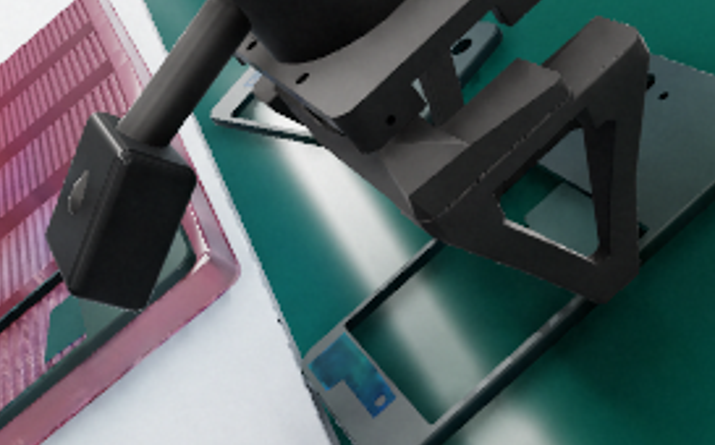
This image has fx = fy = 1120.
- direct distance pixel <687, 349>–pixel <137, 231> (cm): 14.8
- pixel <493, 331> distance to camera (cm): 34.9
- depth order pixel <543, 132> vs pixel <352, 328> - farther: pixel <352, 328>
- pixel <137, 231> vs pixel <252, 205> closest: pixel <137, 231>
- measured depth of pixel <687, 349> (cm): 30.2
- pixel <352, 328> / pixel <252, 205> distance (cm): 12.4
- pixel <543, 132> to pixel <493, 331> dist (cm): 10.2
- depth reading for pixel <433, 92> (cm): 37.8
